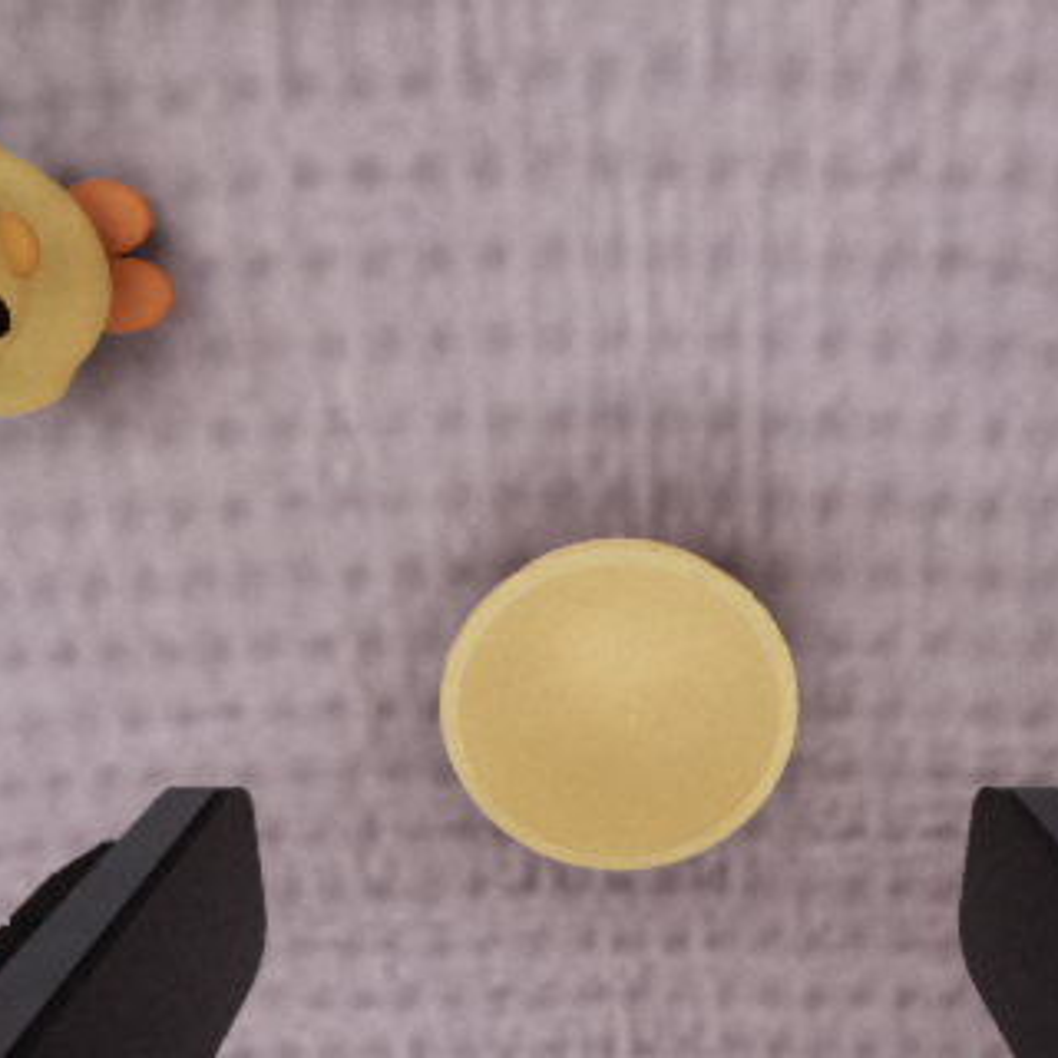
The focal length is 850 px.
From this photo, how wide is the yellow bowl (centimetres)? Answer: 4.9 centimetres
What's the camera depth reading for the yellow bowl (centimetres)? Answer: 13.4 centimetres
